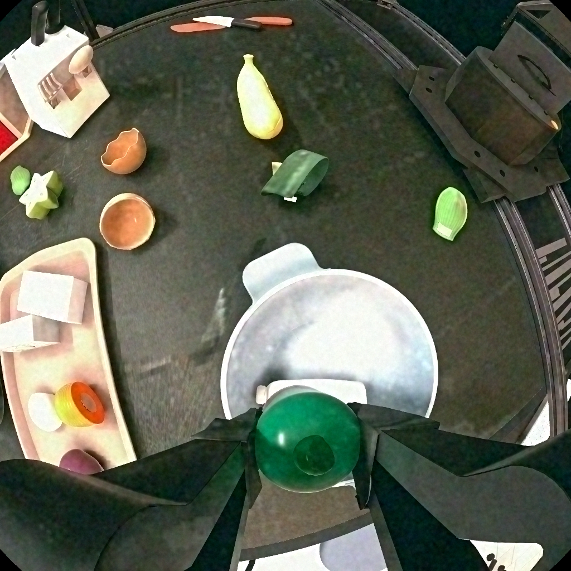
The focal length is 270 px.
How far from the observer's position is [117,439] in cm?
15.7

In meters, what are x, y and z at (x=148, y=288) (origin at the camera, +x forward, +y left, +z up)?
(0.185, 0.105, -0.002)

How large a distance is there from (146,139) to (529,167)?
0.431m

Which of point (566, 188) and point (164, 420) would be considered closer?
point (164, 420)

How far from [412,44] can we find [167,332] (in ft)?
1.799

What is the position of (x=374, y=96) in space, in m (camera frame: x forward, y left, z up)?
(0.241, -0.102, 0.216)

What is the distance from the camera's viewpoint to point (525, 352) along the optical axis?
0.191 metres

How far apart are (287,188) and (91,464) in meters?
0.257

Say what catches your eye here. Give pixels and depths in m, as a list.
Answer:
- egg shell [126,225]: 0.190 m
- toy kitchen knife [238,21]: 0.254 m

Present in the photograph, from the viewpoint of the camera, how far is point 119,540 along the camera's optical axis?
0.46 inches

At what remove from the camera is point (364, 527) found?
1.287 feet

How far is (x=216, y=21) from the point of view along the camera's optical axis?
10.25 inches

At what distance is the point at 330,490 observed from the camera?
162 millimetres

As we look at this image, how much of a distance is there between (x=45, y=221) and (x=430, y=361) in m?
0.352

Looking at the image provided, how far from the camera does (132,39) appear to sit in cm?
26.1

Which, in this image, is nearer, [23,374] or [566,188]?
[23,374]

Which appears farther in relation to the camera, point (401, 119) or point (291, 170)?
point (401, 119)

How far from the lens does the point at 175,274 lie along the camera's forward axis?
0.189 meters
